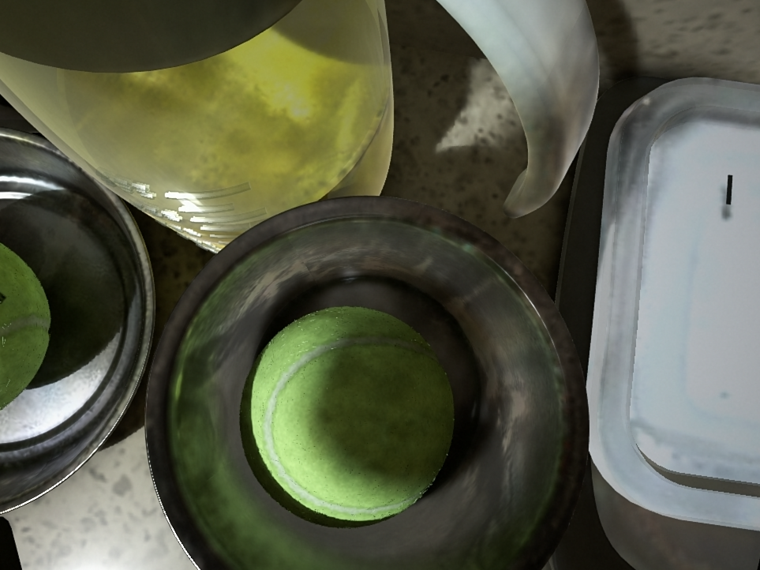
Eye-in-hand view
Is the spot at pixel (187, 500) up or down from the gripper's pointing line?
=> down
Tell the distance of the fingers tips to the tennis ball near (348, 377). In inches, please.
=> 2.7 inches
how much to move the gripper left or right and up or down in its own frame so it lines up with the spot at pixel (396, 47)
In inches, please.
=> 0.2 inches to the right, 2.7 inches up
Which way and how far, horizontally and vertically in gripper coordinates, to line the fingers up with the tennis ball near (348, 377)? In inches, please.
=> 0.4 inches to the left, 0.7 inches down
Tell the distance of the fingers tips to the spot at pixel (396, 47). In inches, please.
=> 7.8 inches
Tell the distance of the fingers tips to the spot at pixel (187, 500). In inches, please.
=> 2.9 inches
